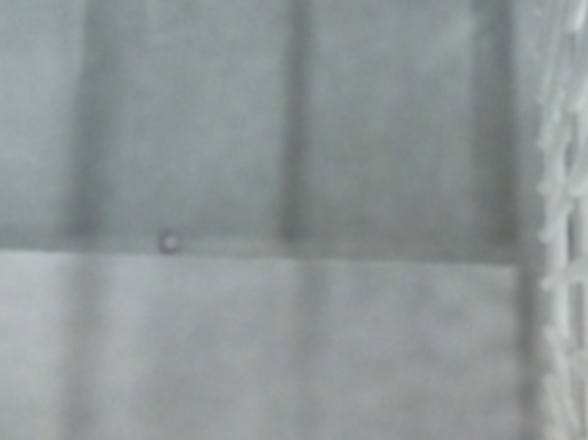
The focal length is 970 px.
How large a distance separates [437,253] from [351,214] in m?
0.038

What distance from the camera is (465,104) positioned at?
407 millimetres

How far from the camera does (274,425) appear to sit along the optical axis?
0.391m

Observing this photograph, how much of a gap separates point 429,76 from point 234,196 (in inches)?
3.82

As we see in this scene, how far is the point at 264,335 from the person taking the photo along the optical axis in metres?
0.394

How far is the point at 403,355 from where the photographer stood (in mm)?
383

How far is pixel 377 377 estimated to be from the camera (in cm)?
38.4

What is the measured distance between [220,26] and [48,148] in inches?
3.89

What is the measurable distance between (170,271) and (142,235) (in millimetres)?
35

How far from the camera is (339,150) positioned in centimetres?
41.6

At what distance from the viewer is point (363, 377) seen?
1.264 feet

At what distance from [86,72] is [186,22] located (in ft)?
0.175

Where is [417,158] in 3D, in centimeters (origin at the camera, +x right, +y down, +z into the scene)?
(5.1, -2.6, 40.9)

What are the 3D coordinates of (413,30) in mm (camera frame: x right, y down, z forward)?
(50, -80, 413)

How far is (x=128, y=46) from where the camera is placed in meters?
0.440

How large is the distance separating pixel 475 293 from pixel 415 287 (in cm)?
2.2

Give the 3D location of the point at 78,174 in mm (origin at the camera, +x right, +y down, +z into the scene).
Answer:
(-99, -21, 440)

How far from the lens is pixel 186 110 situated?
43.2 cm
